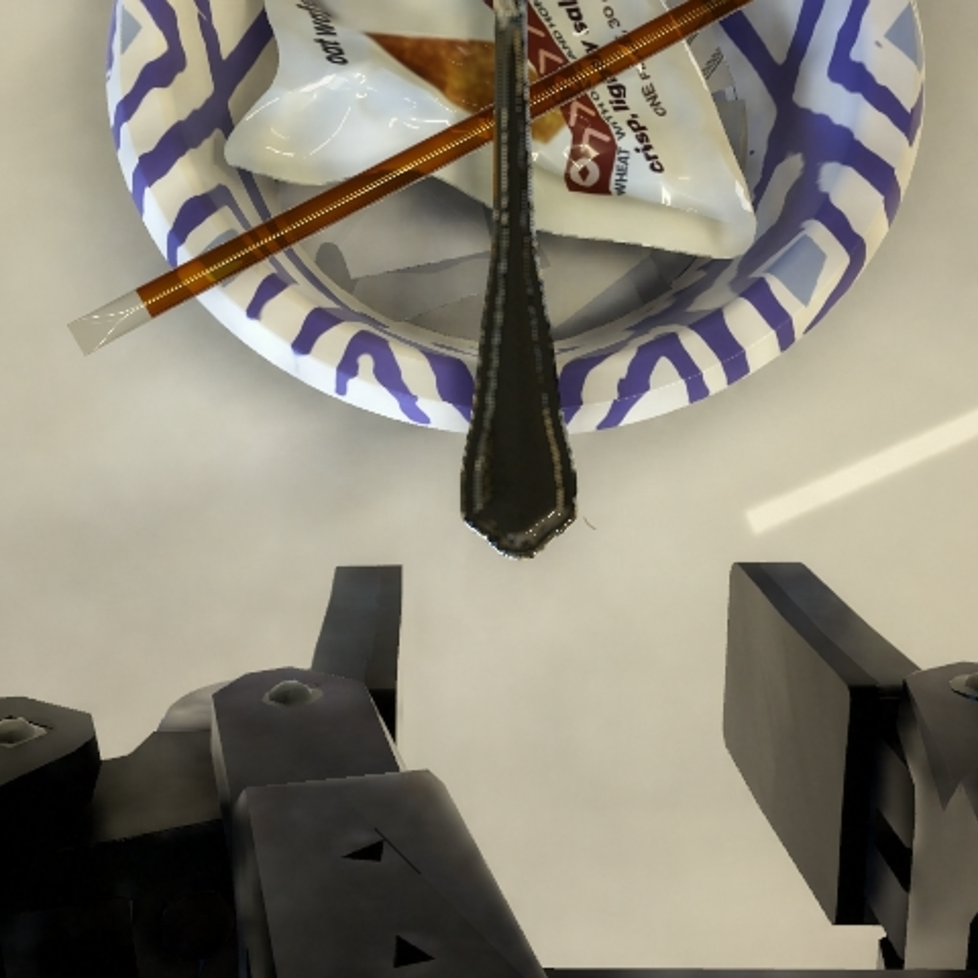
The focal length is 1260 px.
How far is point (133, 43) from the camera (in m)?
0.232
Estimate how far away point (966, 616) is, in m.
0.241
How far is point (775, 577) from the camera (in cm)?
12.7
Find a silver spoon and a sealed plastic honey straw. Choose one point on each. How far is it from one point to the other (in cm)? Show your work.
Silver spoon: at (518, 469), depth ≈ 20.1 cm
Sealed plastic honey straw: at (386, 176), depth ≈ 21.9 cm
Offset across the image ≈ 5.6 cm
Depth offset = 21.9 - 20.1 = 1.8 cm
Straight-line distance = √(offset across the image² + depth offset²) = √(5.6² + 1.8²) = 5.9 cm
